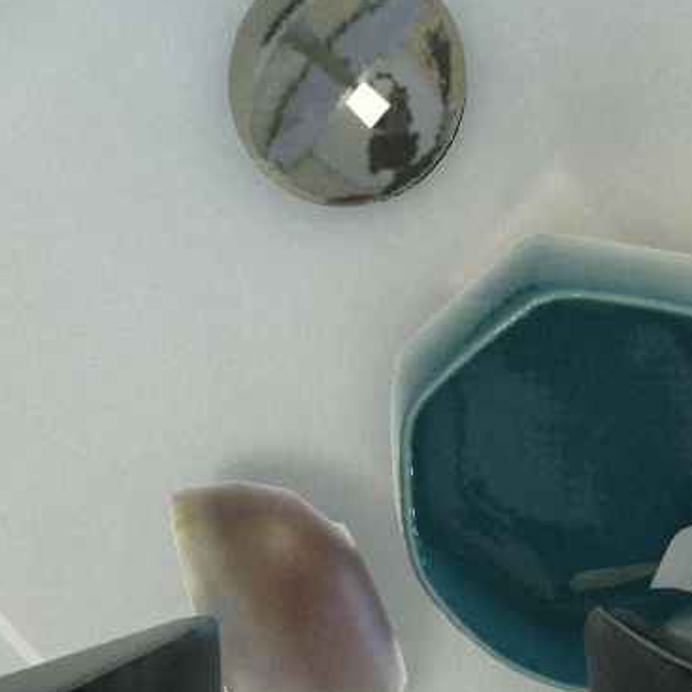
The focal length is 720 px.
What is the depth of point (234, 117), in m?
0.202
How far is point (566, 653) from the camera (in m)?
0.180
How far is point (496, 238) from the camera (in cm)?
20.4
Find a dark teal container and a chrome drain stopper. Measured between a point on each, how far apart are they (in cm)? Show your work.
Dark teal container: at (657, 357), depth: about 19.4 cm
Chrome drain stopper: at (374, 34), depth: about 18.8 cm
Difference across the image: about 11.3 cm
Depth difference = 19.4 - 18.8 = 0.6 cm
Straight-line distance = sqrt(difference across the image^2 + depth difference^2) = sqrt(11.3^2 + 0.6^2) = 11.3 cm
